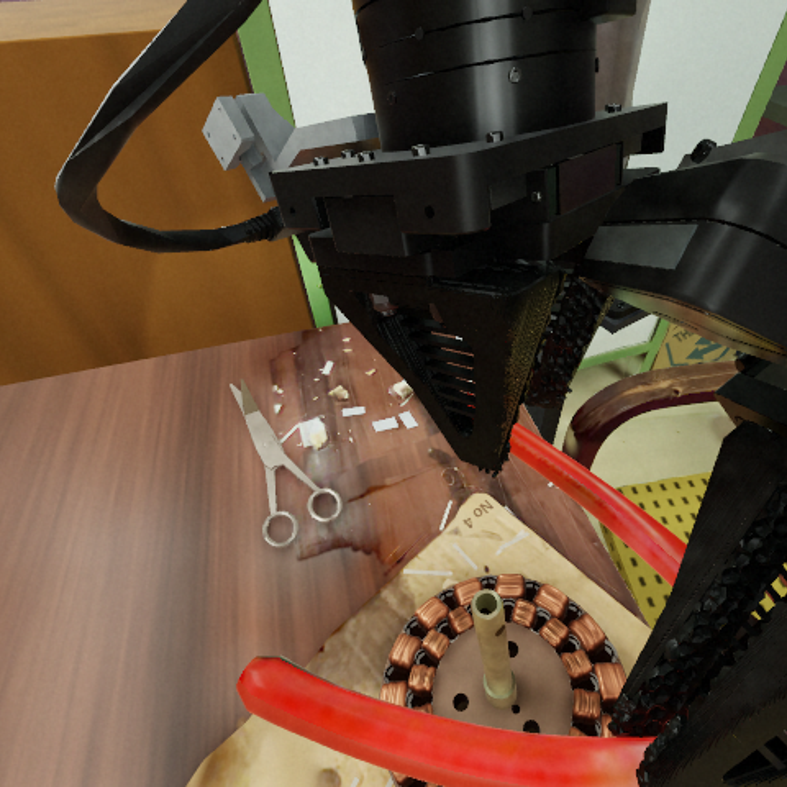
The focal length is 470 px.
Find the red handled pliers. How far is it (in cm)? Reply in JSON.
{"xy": [484, 759], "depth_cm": 10.0}
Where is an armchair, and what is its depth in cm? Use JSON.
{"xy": [609, 417], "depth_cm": 59.8}
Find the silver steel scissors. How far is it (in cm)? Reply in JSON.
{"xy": [263, 435], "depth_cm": 41.1}
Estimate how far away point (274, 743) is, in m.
0.26
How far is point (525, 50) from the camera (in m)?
0.10
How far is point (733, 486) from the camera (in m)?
0.11
